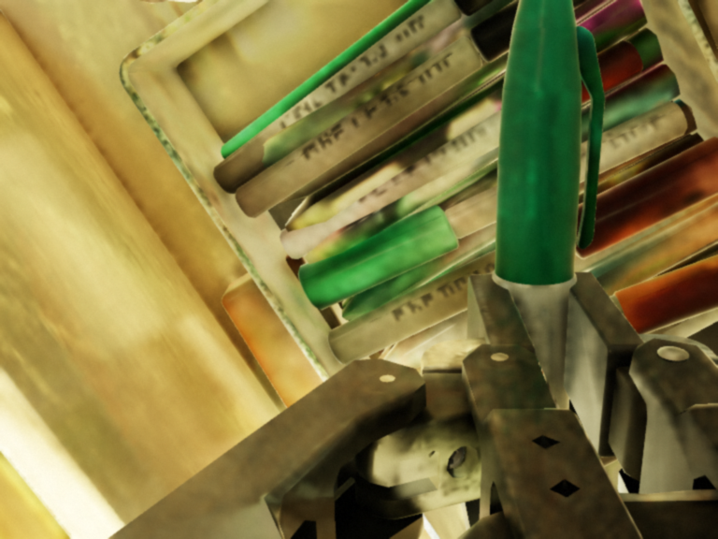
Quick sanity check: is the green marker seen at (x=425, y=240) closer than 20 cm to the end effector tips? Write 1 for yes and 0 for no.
1
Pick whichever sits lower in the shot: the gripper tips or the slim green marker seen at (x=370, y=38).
the gripper tips
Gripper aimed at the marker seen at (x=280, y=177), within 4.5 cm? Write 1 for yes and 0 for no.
0
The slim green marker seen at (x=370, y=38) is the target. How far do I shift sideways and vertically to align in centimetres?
left by 3.2 cm and up by 4.8 cm
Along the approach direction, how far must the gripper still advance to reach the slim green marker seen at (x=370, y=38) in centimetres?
approximately 10.4 cm
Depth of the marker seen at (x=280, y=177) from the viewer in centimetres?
approximately 25.1 cm
